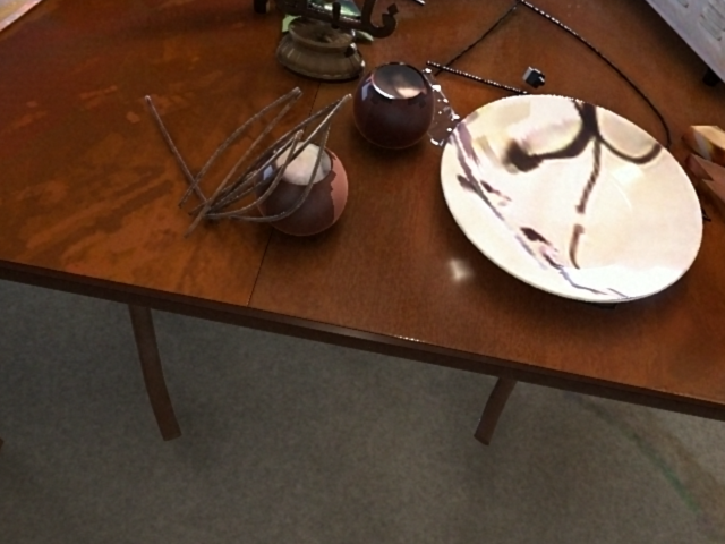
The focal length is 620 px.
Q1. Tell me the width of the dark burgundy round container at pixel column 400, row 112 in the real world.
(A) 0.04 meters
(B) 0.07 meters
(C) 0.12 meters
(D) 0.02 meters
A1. (B) 0.07 meters

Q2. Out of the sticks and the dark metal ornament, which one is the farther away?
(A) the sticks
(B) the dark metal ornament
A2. (B) the dark metal ornament

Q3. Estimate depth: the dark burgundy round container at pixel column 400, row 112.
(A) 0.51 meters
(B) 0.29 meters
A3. (A) 0.51 meters

